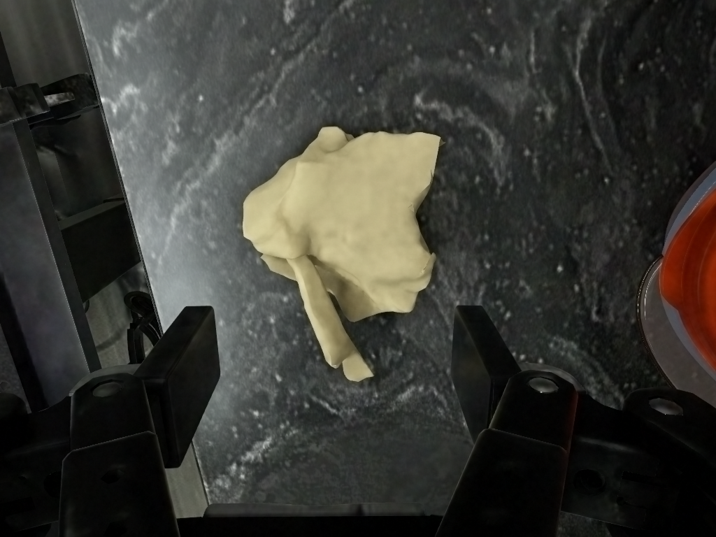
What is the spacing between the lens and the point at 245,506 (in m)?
0.069

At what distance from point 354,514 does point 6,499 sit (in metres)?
0.061

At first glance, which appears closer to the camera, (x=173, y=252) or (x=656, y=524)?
(x=656, y=524)

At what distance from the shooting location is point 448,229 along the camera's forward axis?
206 mm

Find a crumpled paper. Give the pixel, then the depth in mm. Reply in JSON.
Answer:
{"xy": [350, 252], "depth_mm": 171}

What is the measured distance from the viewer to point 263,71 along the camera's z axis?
18.9cm

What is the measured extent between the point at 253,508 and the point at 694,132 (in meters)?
0.205

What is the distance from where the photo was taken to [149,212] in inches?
8.12

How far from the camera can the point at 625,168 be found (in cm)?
19.8

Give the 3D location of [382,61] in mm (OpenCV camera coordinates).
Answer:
(9, -75, 187)

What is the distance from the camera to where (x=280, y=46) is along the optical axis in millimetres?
186

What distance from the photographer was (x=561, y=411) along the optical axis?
8.4 cm

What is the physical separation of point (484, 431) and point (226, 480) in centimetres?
20.7

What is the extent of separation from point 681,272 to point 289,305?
143mm

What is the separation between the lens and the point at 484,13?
0.182 meters

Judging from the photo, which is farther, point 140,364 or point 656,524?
point 140,364

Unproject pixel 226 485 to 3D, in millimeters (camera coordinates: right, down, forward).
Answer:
(-63, 104, 248)

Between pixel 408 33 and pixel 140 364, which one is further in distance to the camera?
pixel 408 33
